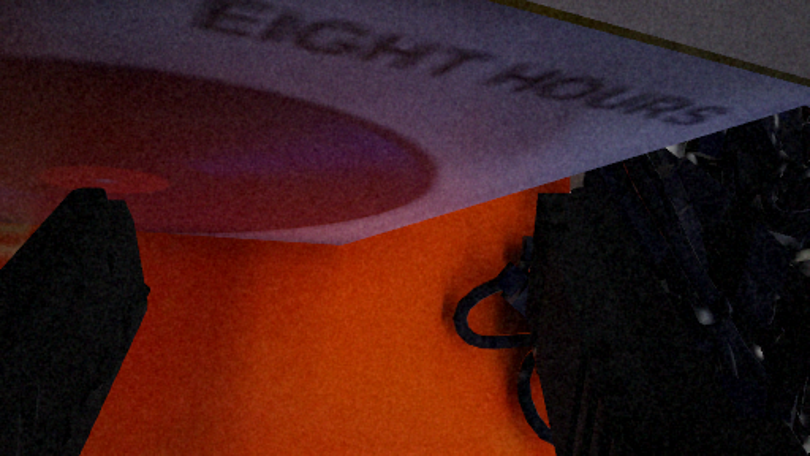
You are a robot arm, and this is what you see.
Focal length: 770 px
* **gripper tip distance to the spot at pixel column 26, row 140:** 42 mm
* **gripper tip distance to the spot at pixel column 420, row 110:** 18 mm
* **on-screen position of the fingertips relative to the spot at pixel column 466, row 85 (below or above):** below
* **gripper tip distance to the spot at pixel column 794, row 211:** 188 mm
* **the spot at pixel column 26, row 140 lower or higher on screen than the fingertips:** higher
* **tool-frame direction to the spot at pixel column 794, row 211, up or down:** down
